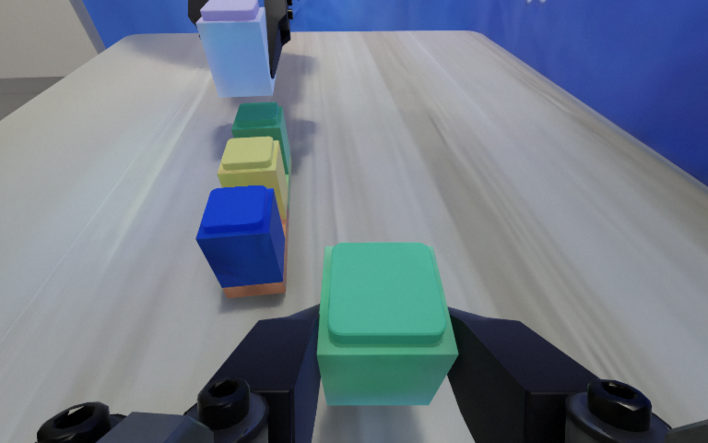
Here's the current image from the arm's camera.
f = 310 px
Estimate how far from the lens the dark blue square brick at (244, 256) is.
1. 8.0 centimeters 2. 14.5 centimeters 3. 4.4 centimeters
2
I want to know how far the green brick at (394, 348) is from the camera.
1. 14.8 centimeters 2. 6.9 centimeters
2
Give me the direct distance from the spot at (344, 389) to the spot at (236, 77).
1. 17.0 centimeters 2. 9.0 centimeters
1
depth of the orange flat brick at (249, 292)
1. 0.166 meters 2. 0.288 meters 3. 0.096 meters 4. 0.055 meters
1
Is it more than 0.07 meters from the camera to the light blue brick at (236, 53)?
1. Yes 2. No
1
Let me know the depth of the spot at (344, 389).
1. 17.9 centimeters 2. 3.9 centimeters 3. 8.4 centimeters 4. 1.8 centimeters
3
